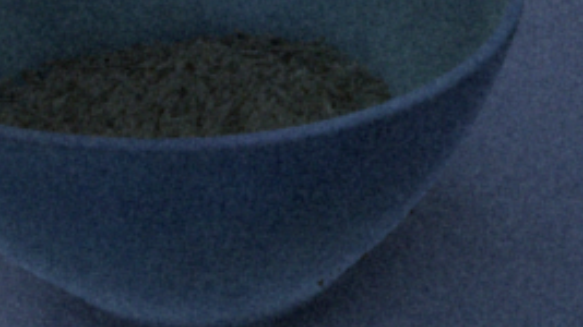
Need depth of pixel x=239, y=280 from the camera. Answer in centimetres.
14.3 cm
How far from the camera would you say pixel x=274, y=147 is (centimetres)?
11.6 cm
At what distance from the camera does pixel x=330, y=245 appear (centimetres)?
14.3 cm
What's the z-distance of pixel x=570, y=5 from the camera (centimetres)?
33.8 cm
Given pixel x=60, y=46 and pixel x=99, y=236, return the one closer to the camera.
pixel x=99, y=236
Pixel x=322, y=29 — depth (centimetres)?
24.0 cm
